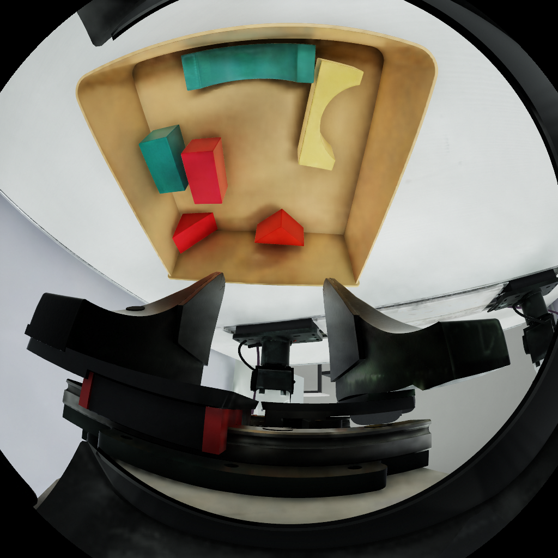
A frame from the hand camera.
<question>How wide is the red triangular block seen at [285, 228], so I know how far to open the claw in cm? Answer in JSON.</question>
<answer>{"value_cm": 4.8}</answer>
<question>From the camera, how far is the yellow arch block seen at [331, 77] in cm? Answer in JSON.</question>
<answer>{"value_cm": 9.2}</answer>
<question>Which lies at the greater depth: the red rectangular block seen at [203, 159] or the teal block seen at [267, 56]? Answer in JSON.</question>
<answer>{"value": "red rectangular block"}</answer>
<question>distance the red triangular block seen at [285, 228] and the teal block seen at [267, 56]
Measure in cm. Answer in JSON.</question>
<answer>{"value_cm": 14.5}</answer>
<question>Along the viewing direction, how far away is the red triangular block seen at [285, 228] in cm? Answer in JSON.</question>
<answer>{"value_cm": 20.7}</answer>
